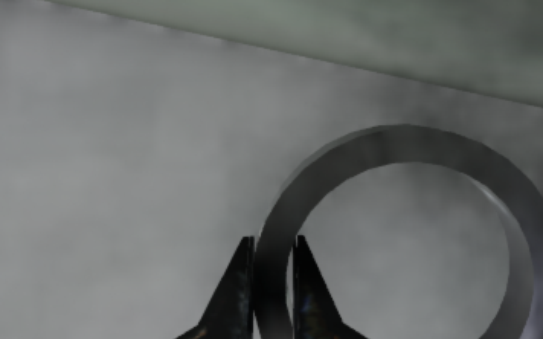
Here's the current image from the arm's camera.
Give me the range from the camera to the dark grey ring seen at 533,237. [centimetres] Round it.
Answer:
14
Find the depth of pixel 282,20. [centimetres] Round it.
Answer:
13
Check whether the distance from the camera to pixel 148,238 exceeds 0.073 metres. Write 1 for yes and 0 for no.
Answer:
1
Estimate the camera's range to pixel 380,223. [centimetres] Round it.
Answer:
18
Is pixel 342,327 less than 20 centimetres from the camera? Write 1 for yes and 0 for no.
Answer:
1
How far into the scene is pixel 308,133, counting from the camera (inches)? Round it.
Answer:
7
